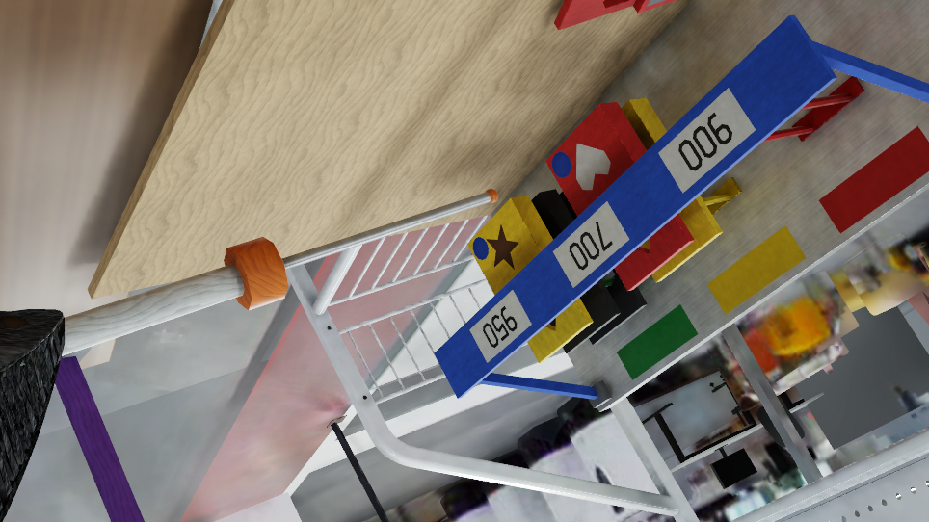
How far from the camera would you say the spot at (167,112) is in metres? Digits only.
0.605
